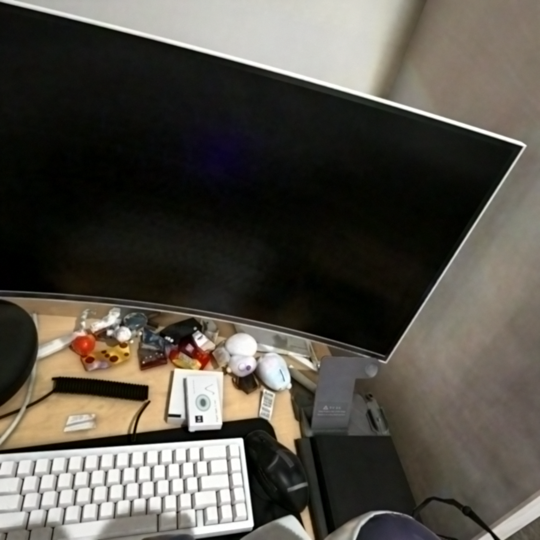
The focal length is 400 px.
(1) Guess how far the black mouse at pixel (x=285, y=483) is from the lens. Answer in a sentence.
Solution: Its depth is about 566 millimeters.
(2) Which is nearer to the camera, would you say: the monitor at pixel (x=207, y=144) or the white cable at pixel (x=32, y=374)? Answer in a sentence.
Solution: The monitor is the nearer one.
(3) What is the distance between the white cable at pixel (x=32, y=374) and the grey stand at pixel (x=333, y=398), measured point to point? Tell me briefly.
Solution: About 487 millimeters, straight-line.
(4) From where this photo was taken, how far away is the grey stand at pixel (x=333, y=398)? Tell me briefly.
Solution: 682 millimeters.
(5) closer one? pixel (x=385, y=375) / pixel (x=114, y=324)
Answer in a sentence.
Solution: Pixel (x=114, y=324) sits closer.
